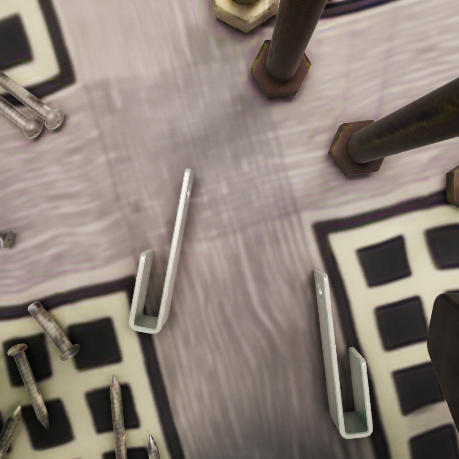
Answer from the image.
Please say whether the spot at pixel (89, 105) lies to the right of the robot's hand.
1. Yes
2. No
2
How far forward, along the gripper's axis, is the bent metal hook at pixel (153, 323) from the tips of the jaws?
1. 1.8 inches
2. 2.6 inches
1
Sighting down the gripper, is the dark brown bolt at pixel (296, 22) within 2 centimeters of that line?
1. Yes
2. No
2
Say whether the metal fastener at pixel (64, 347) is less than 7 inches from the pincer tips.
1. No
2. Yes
2
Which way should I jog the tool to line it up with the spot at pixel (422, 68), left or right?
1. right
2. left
1
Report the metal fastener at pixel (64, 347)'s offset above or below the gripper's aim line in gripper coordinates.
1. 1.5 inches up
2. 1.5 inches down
2
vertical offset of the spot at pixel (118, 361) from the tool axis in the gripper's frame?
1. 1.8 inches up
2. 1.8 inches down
2
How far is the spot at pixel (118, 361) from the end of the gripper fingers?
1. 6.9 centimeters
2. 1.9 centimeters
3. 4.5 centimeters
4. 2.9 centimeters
1
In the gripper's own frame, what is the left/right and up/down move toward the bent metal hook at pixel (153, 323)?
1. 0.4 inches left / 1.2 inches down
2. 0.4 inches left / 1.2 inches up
1
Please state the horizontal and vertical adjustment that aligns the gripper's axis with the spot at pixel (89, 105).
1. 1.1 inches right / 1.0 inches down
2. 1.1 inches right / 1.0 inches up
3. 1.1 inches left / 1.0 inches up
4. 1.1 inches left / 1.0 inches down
3
